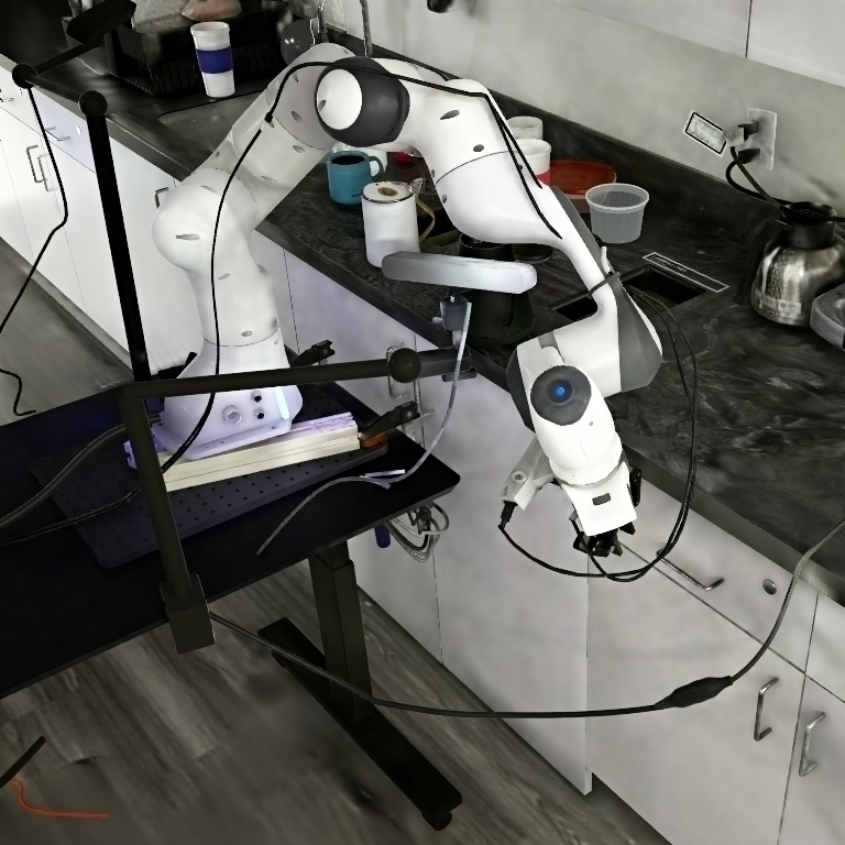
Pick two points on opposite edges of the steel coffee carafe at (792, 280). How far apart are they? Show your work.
Physical size ≈ 17.3 cm
Edge pixels: (776, 325), (814, 224)
Size in pixels = √((814 - 776)² + (325 - 224)²) = 108 px
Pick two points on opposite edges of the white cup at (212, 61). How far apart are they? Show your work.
Physical size ≈ 17.6 cm
Edge pixels: (209, 22), (216, 96)
Size in pixels = √((216 - 209)² + (96 - 22)²) = 74 px
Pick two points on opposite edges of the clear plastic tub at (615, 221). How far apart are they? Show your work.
Physical size ≈ 9.9 cm
Edge pixels: (589, 212), (643, 212)
Size in pixels = 643 - 589 = 54 px
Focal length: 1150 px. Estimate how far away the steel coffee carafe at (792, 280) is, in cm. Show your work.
Depth = focal length · physical size / size in pixels = 1150 · 17.3 / 108 = 184.2 cm
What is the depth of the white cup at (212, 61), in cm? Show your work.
Depth = focal length · physical size / size in pixels = 1150 · 17.6 / 74 = 273.5 cm
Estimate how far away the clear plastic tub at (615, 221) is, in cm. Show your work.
Depth = focal length · physical size / size in pixels = 1150 · 9.9 / 54 = 210.8 cm
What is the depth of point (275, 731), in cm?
227.8
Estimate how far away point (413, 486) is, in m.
1.72
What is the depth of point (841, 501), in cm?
148.9
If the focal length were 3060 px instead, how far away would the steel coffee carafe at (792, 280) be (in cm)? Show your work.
Depth = focal length · physical size / size in pixels = 3060 · 17.3 / 108 = 490.2 cm
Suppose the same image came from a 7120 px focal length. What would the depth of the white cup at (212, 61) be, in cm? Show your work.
Depth = focal length · physical size / size in pixels = 7120 · 17.6 / 74 = 1693.4 cm
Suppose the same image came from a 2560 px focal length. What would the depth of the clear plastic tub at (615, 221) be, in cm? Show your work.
Depth = focal length · physical size / size in pixels = 2560 · 9.9 / 54 = 469.3 cm
